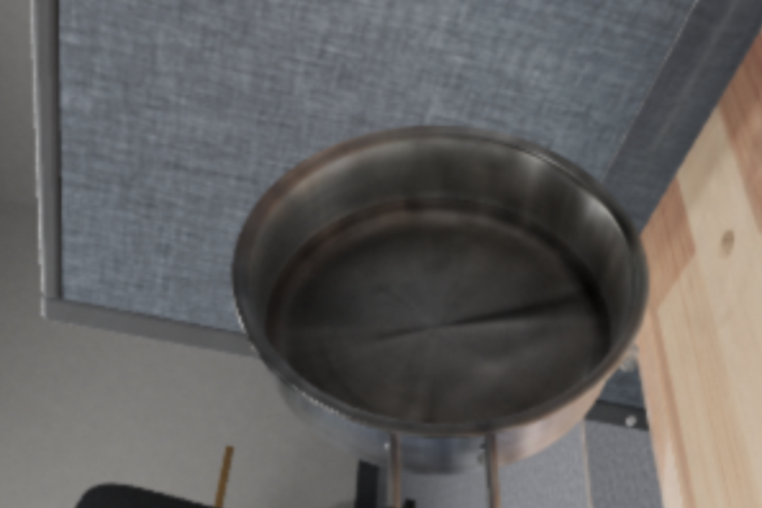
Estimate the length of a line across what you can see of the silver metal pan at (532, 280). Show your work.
Real span ≈ 9.0 cm
Edge pixels: (331, 445), (635, 227)
Span in the image = √((635 − 331)² + (445 − 227)²) = 374 px
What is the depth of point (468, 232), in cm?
26.7
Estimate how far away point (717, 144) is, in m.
0.31
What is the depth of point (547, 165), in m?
0.25
